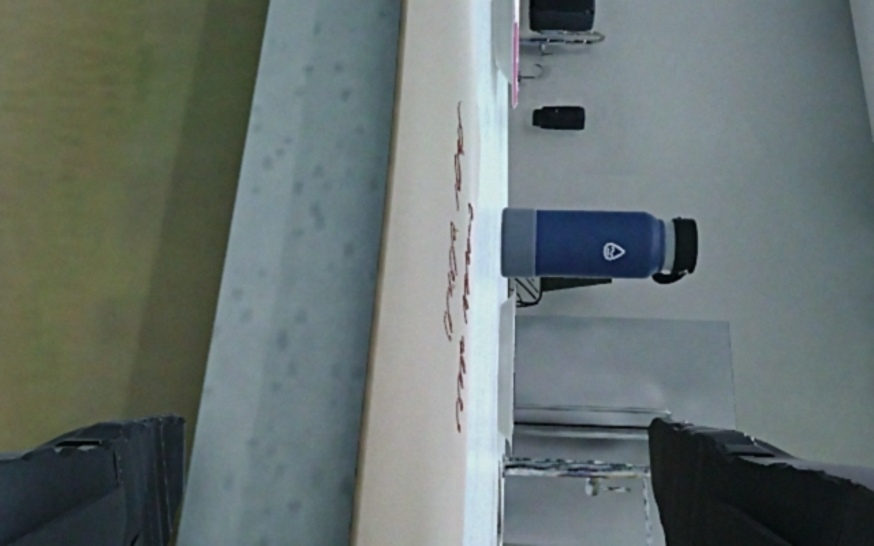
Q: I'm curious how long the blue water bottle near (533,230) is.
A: 21.5 cm
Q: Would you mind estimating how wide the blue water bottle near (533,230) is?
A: 8.6 cm
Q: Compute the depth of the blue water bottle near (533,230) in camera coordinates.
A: 119.5 cm
